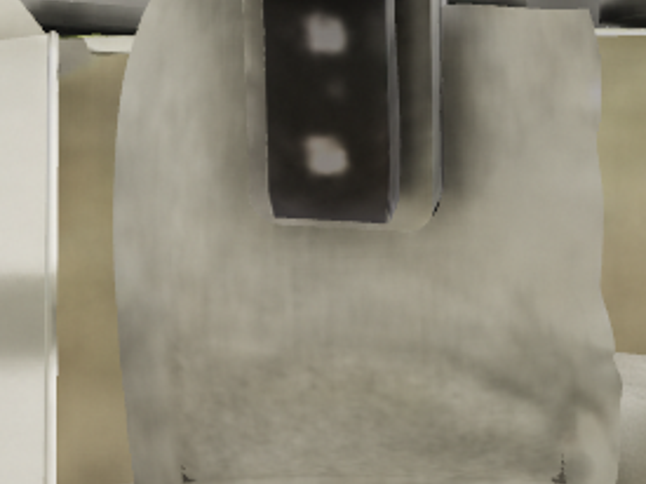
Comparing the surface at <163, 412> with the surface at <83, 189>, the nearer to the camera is the surface at <163, 412>.
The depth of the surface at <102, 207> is 65 cm.
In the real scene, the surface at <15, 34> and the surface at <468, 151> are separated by 12 cm, point to point.
